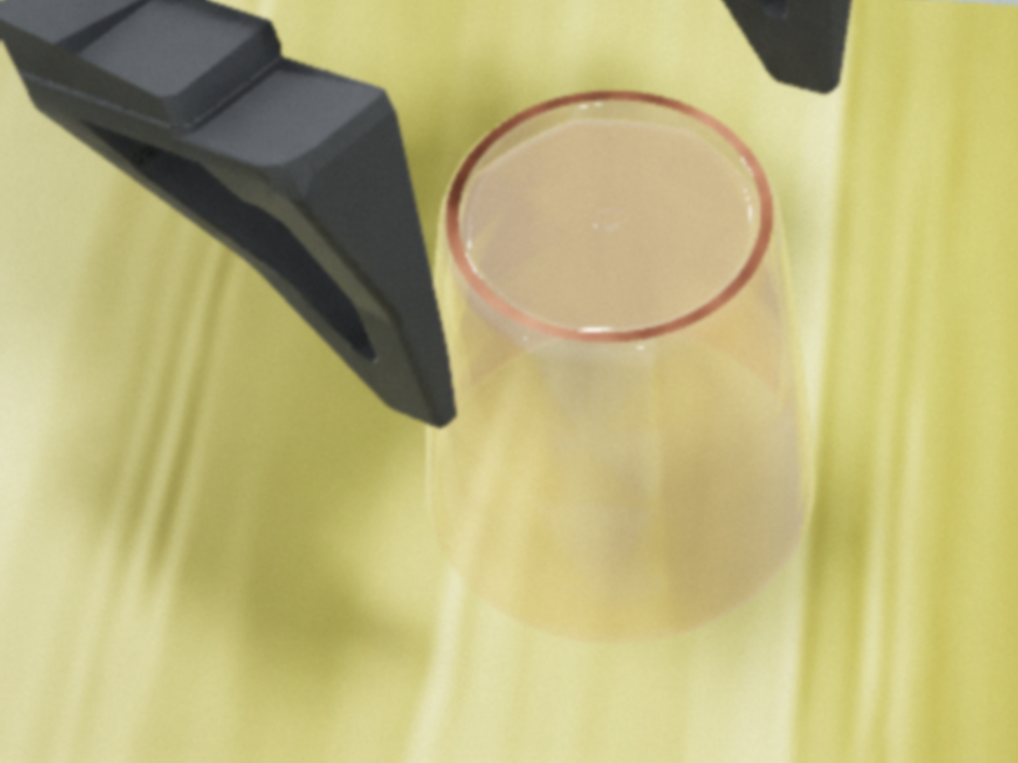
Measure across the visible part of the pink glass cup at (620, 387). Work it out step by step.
True size ≈ 9.8 cm
Opposite edges: (620, 91), (620, 643)
Size in the image = 643 − 91 = 552 px
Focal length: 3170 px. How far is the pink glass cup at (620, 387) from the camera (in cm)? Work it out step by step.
Depth = focal length × true size ÷ size in the image = 3170 × 9.8 ÷ 552 = 56.3 cm
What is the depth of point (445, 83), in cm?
64.7
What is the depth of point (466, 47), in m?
0.65
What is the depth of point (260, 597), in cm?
56.7
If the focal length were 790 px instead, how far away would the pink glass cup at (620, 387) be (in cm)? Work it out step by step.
Depth = focal length × true size ÷ size in the image = 790 × 9.8 ÷ 552 = 14.0 cm
